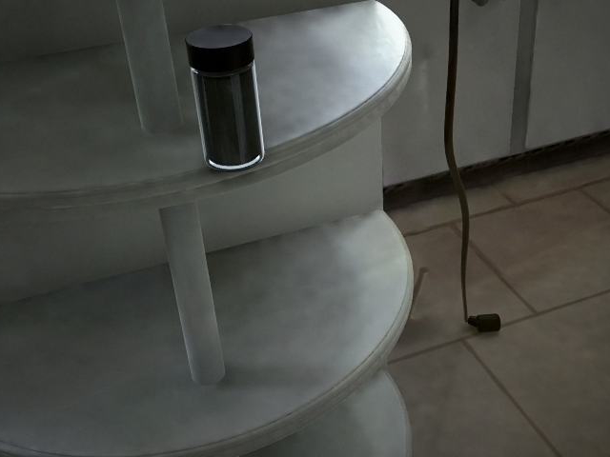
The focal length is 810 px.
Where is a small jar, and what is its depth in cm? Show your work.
Location: (238, 136)
Endpoints: (198, 121), (260, 114)
Apparent span = √((260 − 198)² + (121 − 114)²) = 62 px
Physical span ≈ 4.2 cm
Distance = focal length × physical span ÷ apparent span = 810 × 4.2 ÷ 62 = 54.9 cm
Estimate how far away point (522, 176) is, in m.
1.75
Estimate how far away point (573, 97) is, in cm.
166.9
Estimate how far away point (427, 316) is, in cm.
137.1
